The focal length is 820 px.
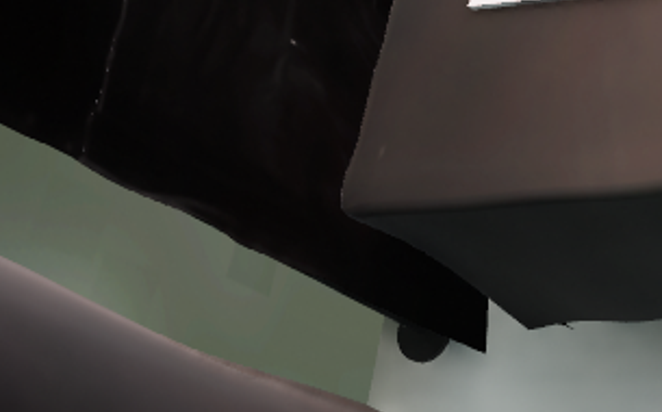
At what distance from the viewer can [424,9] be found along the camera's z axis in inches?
29.43

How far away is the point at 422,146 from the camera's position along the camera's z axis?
67.3 cm

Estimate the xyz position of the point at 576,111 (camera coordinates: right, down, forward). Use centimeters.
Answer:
(18.2, -6.9, 58.3)

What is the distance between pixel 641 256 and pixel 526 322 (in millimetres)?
229

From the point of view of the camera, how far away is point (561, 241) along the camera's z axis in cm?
65.3

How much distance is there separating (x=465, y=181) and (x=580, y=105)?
0.105 metres

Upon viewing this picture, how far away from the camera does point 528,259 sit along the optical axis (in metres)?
0.706

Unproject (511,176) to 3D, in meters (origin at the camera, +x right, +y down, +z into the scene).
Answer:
(0.136, -0.022, 0.599)

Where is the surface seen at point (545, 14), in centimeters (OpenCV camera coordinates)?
(17.7, -15.6, 64.5)

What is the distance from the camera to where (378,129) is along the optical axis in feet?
2.335

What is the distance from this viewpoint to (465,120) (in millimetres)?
655

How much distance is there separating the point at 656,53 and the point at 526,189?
0.134 m

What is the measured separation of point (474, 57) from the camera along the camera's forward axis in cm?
68.1

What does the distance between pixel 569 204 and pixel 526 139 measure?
0.204 ft

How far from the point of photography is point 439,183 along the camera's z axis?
644mm

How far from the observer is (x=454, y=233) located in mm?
683
